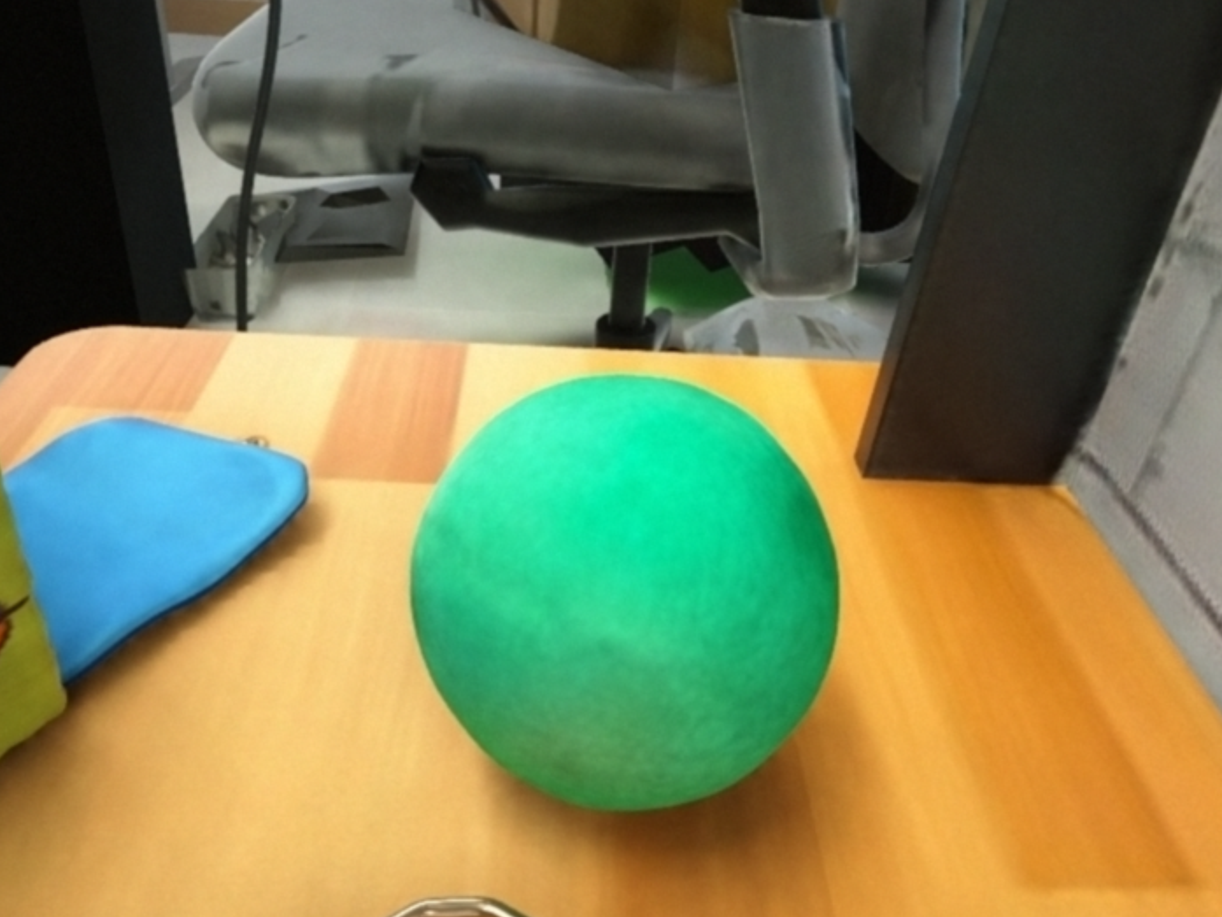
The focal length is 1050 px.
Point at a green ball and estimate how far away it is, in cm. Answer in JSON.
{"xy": [572, 547], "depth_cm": 12.5}
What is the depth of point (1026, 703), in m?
0.18
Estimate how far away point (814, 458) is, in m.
0.25
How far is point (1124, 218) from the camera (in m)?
0.21
